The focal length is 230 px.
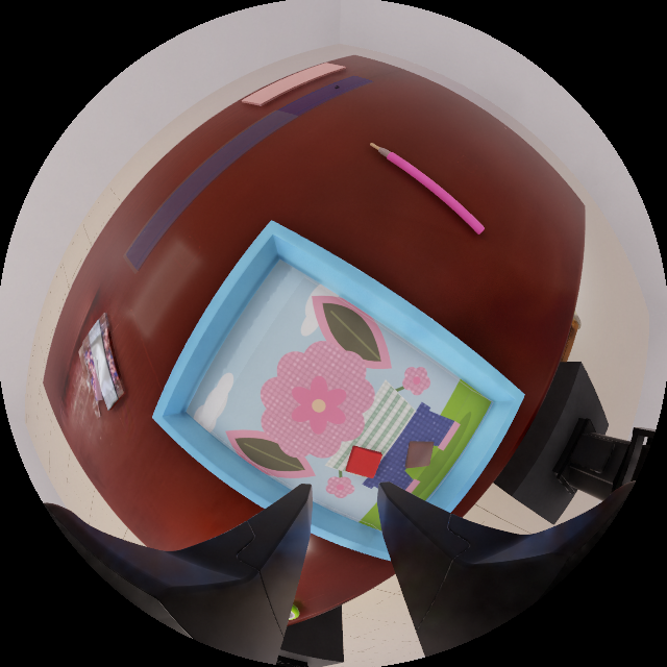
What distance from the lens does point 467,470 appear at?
105 millimetres

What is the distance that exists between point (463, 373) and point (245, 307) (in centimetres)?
12.8

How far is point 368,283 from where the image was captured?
11.1 cm

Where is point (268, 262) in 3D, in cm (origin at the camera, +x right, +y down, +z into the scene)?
(-3.6, -3.9, 12.0)

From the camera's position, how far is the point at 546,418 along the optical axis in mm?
138

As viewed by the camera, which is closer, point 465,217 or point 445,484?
point 445,484

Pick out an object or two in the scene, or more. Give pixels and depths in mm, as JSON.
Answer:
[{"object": "silver striped bead packet", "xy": [105, 376], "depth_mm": 119}, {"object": "pink pen", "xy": [439, 190], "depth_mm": 131}, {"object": "pink card", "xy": [264, 99], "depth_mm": 148}, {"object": "red square block", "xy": [367, 464], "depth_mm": 114}, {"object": "clear purple ruler", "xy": [153, 226], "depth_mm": 132}]

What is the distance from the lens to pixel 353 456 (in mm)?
115

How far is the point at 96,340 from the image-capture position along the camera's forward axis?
0.121 meters

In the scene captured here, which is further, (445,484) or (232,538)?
(445,484)

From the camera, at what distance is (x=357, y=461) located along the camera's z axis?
11.5 cm

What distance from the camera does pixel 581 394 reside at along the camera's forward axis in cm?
12.5

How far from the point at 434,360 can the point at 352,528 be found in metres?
0.114

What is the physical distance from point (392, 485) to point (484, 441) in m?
0.082

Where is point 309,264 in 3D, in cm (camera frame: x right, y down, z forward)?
(-1.3, -3.6, 11.7)

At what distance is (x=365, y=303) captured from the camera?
11.8 cm

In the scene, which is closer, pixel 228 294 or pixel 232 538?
pixel 232 538
